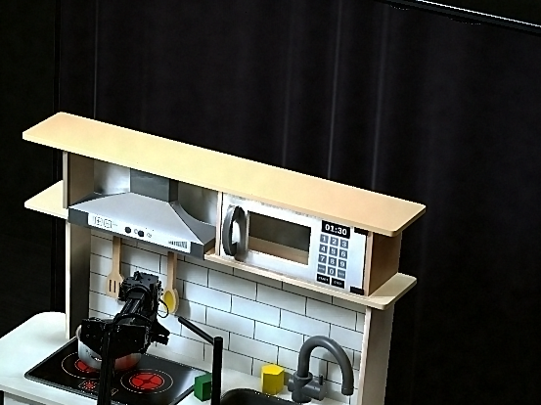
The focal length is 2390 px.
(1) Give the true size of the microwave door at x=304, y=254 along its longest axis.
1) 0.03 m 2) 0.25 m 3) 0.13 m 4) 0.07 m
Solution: 2)
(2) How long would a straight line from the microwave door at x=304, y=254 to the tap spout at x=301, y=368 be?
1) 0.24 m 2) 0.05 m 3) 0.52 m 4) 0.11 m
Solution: 1)
